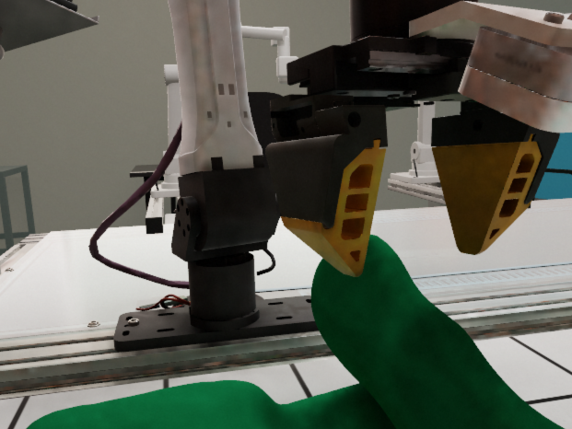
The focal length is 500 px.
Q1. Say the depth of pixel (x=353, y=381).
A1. ~375 mm.

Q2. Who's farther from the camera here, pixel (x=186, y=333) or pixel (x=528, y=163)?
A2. Pixel (x=186, y=333).

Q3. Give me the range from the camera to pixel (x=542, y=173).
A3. ~255 mm.

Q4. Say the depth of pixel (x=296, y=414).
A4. ~311 mm.

